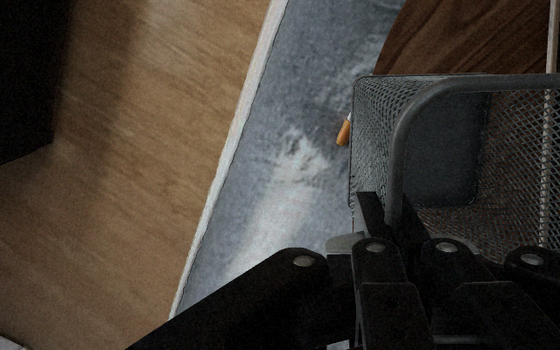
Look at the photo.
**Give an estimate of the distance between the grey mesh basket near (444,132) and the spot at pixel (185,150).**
58.8 inches

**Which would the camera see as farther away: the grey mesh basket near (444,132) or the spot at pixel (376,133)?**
The grey mesh basket near (444,132)

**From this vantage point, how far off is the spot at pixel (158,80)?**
64.4 inches

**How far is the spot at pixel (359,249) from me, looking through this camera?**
4.9 inches

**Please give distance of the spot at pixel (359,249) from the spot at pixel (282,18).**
34.5 inches

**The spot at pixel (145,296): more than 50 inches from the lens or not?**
Yes

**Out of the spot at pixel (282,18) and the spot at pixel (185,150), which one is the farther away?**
The spot at pixel (185,150)

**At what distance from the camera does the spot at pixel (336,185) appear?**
38.6 inches

